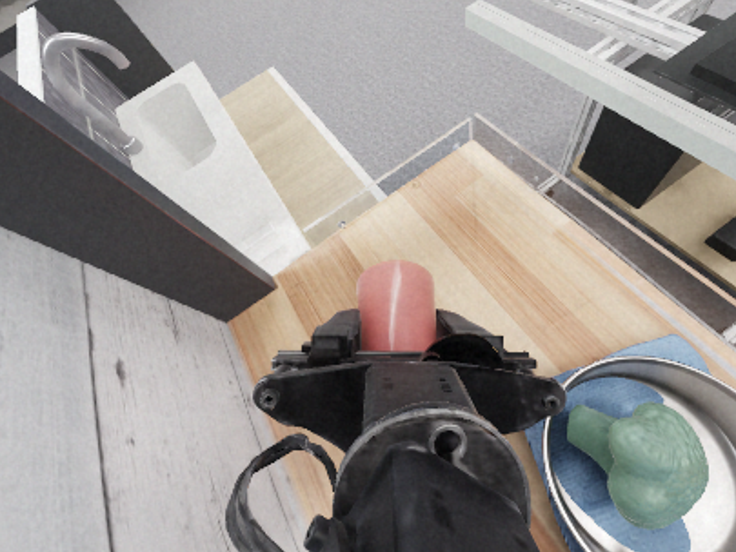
Let me know the depth of the surface at (429, 340).
1: 32 centimetres 2: 16 centimetres
2
delta depth the surface at (224, 82) vs the surface at (627, 364)?
1: 40 centimetres 2: 71 centimetres 3: 128 centimetres
3
What depth would a depth sensor at the camera report for the green broccoli near (651, 445)?
1: 8 centimetres 2: 3 centimetres 3: 4 centimetres 4: 14 centimetres
4
Is the surface at (413, 267) more than 8.8 centimetres from where the picture was taken?
1: Yes 2: No
1
Compare the depth of the surface at (406, 331) and the surface at (409, 138); which is closer to the camera?
1: the surface at (409, 138) 2: the surface at (406, 331)
2
Give me the depth of the surface at (397, 64).
1: 122 centimetres 2: 1035 centimetres 3: 249 centimetres 4: 508 centimetres
1
What's the distance between the surface at (406, 331) and the green broccoli near (651, 445)?
1: 10 centimetres 2: 21 centimetres 3: 43 centimetres 4: 5 centimetres
1
Using depth, how far is the surface at (413, 267) from the surface at (409, 138)?
1: 50 centimetres 2: 205 centimetres 3: 24 centimetres 4: 101 centimetres
4
